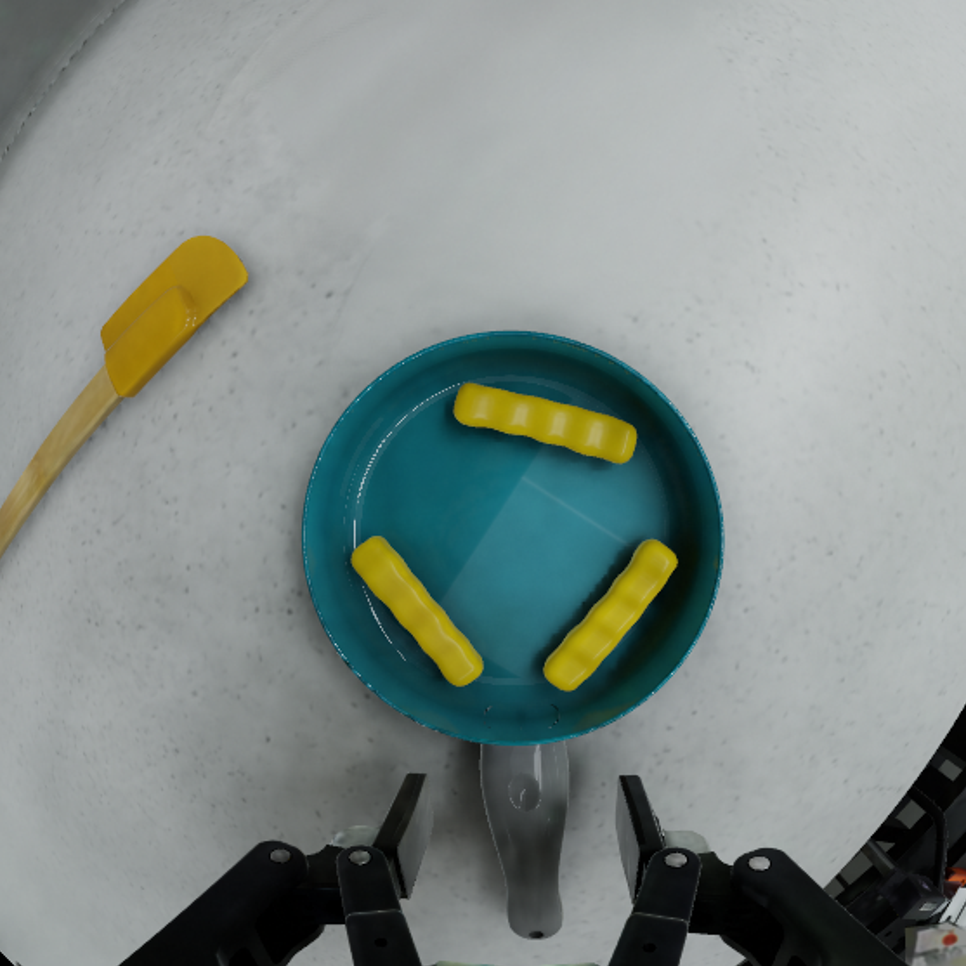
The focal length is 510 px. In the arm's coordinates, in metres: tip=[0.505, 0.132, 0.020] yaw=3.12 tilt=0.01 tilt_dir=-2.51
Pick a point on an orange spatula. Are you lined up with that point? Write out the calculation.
Orange spatula: at (163, 297)
Spot straight below the gripper: (525, 776)
Error right in the picture ≈ -0.133 m
Error up in the picture ≈ 0.161 m
Picture right, in the arm's axes = (cos(yaw), sin(yaw)) = (cos(3.12), sin(3.12)) = (-1.000, 0.022)
Picture up, in the arm's axes = (-sin(yaw), cos(yaw)) = (-0.022, -1.000)
Move = error right · picture right + error up · picture up = -0.133 · (-1.000, 0.022) + 0.161 · (-0.022, -1.000) = (0.129, -0.164) m
New position = tip + move = (0.505, 0.132) + (0.129, -0.164) = (0.634, -0.032) m
Distance to move = √(0.129² + (-0.164)²) = 0.209 m
Lined up (within 0.02 m)? 0.209 ≥ 0.02, so no
